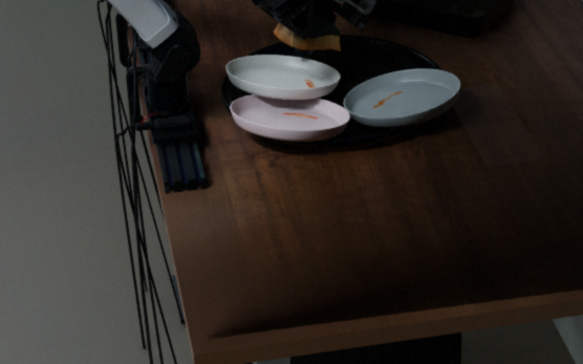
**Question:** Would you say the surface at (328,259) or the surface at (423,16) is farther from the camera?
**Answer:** the surface at (423,16)

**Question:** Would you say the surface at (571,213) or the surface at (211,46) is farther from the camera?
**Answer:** the surface at (211,46)

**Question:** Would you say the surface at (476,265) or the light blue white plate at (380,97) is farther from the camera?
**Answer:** the light blue white plate at (380,97)

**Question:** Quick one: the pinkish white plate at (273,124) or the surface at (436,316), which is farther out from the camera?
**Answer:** the pinkish white plate at (273,124)

